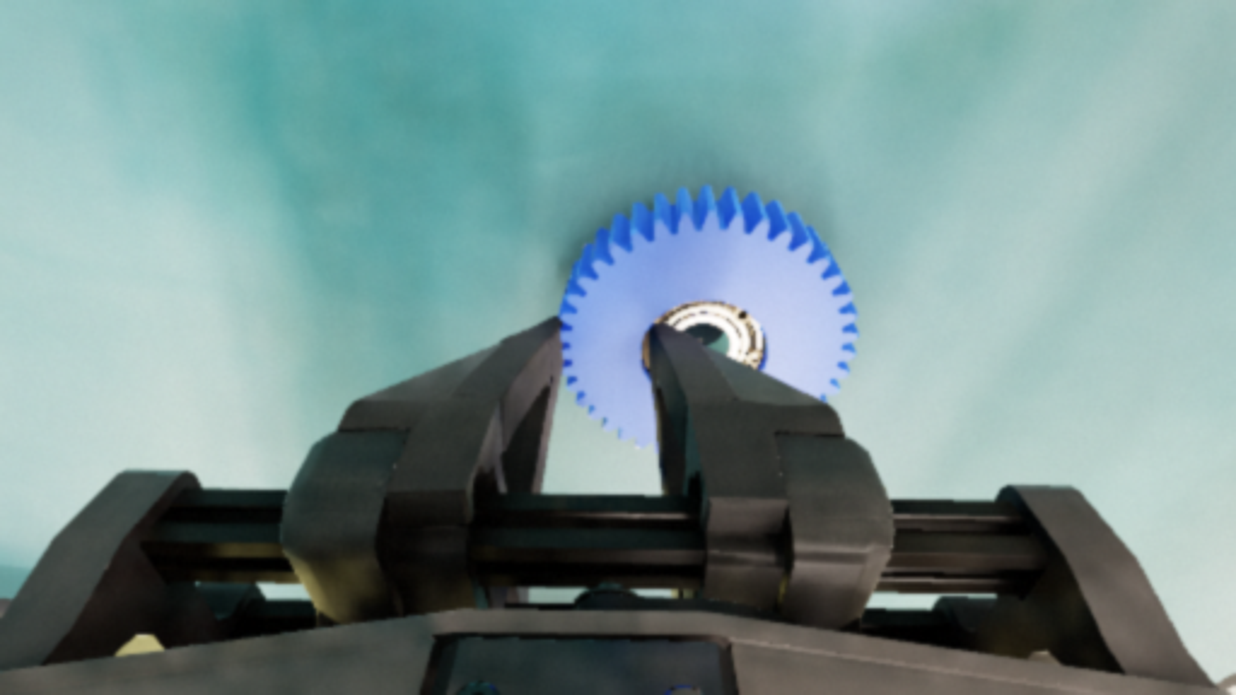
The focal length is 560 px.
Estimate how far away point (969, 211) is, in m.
0.166
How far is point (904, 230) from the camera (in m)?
0.170
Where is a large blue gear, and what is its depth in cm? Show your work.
Location: (761, 278)
Edge pixels: (562, 351), (839, 268)
Span in pixels = sqrt((839 - 562)^2 + (351 - 268)^2) = 289 px
Physical span: about 7.7 cm
Depth = focal length * physical span / span in pixels = 560 * 7.7 / 289 = 14.9 cm
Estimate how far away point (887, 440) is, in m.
0.218
